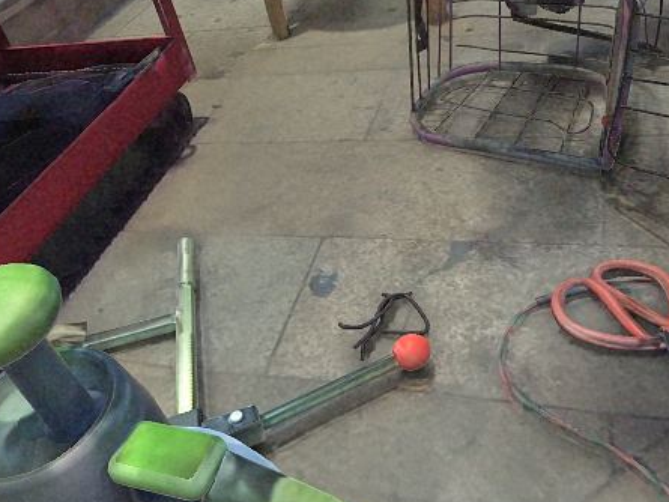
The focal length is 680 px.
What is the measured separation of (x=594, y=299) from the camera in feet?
2.067

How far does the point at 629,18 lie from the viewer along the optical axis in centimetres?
62.5

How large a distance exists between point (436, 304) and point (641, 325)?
0.604 ft

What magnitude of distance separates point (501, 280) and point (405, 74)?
479 mm

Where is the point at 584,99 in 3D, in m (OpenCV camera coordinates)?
(0.322, -0.195, 0.874)

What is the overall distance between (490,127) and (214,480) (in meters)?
0.740

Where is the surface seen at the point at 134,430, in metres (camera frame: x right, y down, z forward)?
(-0.070, 0.063, 0.240)

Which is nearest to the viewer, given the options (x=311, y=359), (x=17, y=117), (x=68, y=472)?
(x=68, y=472)

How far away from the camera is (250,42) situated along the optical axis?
1.259 m

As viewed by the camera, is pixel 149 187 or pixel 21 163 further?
pixel 149 187

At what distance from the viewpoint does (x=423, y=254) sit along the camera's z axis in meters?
0.723

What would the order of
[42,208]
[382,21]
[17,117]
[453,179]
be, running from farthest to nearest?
[382,21] > [17,117] > [453,179] > [42,208]

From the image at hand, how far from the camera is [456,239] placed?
732 millimetres

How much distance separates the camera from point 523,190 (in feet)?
2.541

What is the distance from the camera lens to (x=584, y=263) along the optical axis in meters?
0.668

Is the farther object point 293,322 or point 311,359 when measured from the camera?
point 293,322

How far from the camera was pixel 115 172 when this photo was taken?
0.999 metres

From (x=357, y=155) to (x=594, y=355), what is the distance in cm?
42.6

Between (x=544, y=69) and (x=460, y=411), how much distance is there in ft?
1.822

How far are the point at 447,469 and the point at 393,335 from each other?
151 mm

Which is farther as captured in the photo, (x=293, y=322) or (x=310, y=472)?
(x=293, y=322)

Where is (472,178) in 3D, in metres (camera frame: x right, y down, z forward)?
(0.165, -0.087, 0.810)

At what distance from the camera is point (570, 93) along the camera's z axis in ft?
2.970
